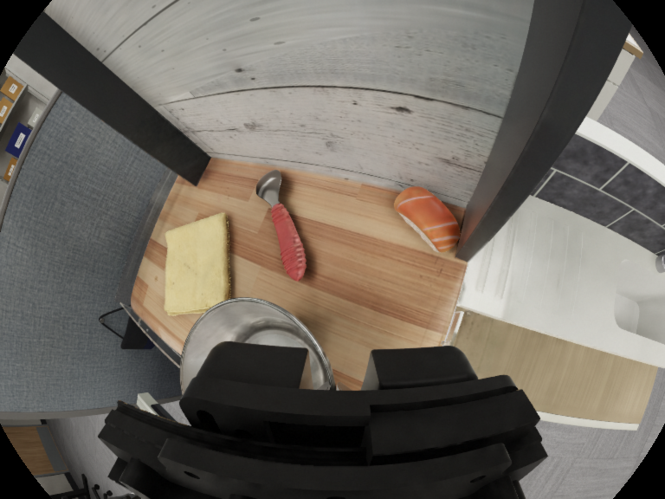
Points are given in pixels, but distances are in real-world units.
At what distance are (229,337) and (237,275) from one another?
8.2 centimetres

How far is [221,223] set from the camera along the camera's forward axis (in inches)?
10.56

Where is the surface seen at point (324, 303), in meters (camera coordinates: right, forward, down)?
(-0.007, 0.224, 0.048)

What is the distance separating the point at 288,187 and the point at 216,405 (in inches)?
10.01

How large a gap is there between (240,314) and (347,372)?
3.99 inches

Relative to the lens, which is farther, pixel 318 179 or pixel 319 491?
pixel 318 179

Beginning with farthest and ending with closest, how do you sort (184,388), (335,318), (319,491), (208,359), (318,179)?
(318,179)
(335,318)
(184,388)
(208,359)
(319,491)

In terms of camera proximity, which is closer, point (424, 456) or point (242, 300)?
point (424, 456)

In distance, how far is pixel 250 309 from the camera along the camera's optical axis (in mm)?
172

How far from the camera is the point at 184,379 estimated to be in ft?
0.496

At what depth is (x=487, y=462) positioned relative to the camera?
21mm

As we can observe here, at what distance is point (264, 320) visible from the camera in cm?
19.0

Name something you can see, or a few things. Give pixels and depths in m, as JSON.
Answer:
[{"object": "spoon", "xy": [295, 248], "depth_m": 0.232}, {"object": "yellow napkin", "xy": [196, 287], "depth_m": 0.261}]

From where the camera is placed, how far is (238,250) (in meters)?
0.265

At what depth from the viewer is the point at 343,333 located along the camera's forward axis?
0.212 metres

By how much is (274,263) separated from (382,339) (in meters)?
0.123

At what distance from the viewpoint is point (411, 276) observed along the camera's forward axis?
0.685 feet

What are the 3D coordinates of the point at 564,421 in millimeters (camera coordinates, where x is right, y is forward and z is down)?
(324, 198, 241)
